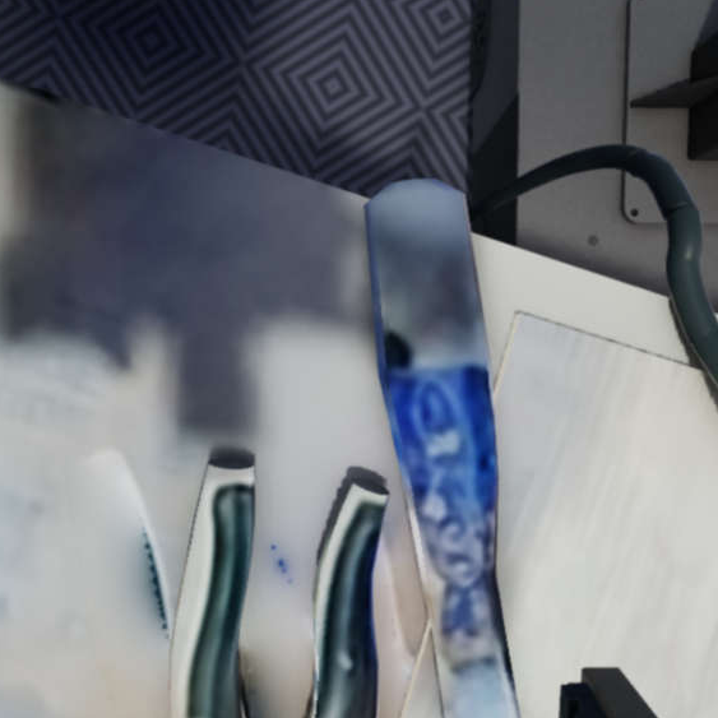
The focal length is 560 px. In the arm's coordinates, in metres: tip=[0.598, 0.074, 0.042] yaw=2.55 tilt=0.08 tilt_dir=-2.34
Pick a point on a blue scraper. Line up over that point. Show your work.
Blue scraper: pixel (441, 458)
Spot straight below the gripper: (311, 462)
Gap right in the picture ≈ 0.044 m
Gap up in the picture ≈ 0.005 m
Picture right, in the arm's axes = (cos(yaw), sin(yaw)) = (cos(2.55), sin(2.55)) = (-0.830, 0.558)
Picture up, in the arm's axes = (-sin(yaw), cos(yaw)) = (-0.558, -0.830)
Move = gap right × picture right + gap up × picture up = 0.044 × (-0.830, 0.558) + 0.005 × (-0.558, -0.830) = (-0.039, 0.020) m
New position = tip + move = (0.598, 0.074) + (-0.039, 0.020) = (0.559, 0.094) m
Distance to move = √((-0.039)² + 0.020²) = 0.044 m
Lined up before the move (within 0.02 m)? 0.044 ≥ 0.02, so no
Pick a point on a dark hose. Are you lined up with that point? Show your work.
Dark hose: pixel (717, 353)
Spot straight below the gripper: (311, 462)
Gap right in the picture ≈ 0.133 m
Gap up in the picture ≈ 0.039 m
Picture right, in the arm's axes = (cos(yaw), sin(yaw)) = (cos(2.55), sin(2.55)) = (-0.830, 0.558)
Picture up, in the arm's axes = (-sin(yaw), cos(yaw)) = (-0.558, -0.830)
Move = gap right × picture right + gap up × picture up = 0.133 × (-0.830, 0.558) + 0.039 × (-0.558, -0.830) = (-0.132, 0.042) m
New position = tip + move = (0.598, 0.074) + (-0.132, 0.042) = (0.466, 0.116) m
Distance to move = √((-0.132)² + 0.042²) = 0.139 m
Lined up (within 0.02 m)? 0.139 ≥ 0.02, so no
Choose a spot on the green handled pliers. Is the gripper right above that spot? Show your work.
Green handled pliers: pixel (212, 608)
Spot straight below the gripper: (311, 462)
Gap right in the picture ≈ -0.031 m
Gap up in the picture ≈ -0.045 m
Picture right, in the arm's axes = (cos(yaw), sin(yaw)) = (cos(2.55), sin(2.55)) = (-0.830, 0.558)
Picture up, in the arm's axes = (-sin(yaw), cos(yaw)) = (-0.558, -0.830)
Move = gap right × picture right + gap up × picture up = -0.031 × (-0.830, 0.558) + (-0.045) × (-0.558, -0.830) = (0.051, 0.020) m
New position = tip + move = (0.598, 0.074) + (0.051, 0.020) = (0.649, 0.094) m
Distance to move = √(0.051² + 0.020²) = 0.055 m
Lined up (within 0.02 m)? 0.055 ≥ 0.02, so no
